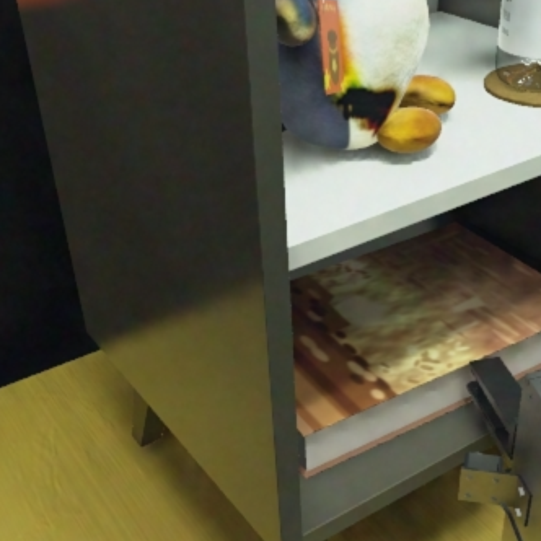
The z-distance from the camera to the spot at (x=8, y=79) is 819 millimeters.
The spot at (x=479, y=416) and the spot at (x=211, y=44) sit about 358 millimeters from each other.
The spot at (x=127, y=26) is at a depth of 483 millimeters.
Given the spot at (x=211, y=44) and the spot at (x=105, y=316), the farther one from the lens is the spot at (x=105, y=316).
The actual distance between the spot at (x=277, y=360) and the spot at (x=396, y=325) is close to 221 millimeters.
The estimated depth of the spot at (x=479, y=416) from the camera is 635 millimeters.
Of the pair the spot at (x=396, y=325) and the spot at (x=277, y=360), the one farther out is the spot at (x=396, y=325).
As the crow flies, the spot at (x=8, y=79) to the spot at (x=105, y=316) is 256 millimeters.
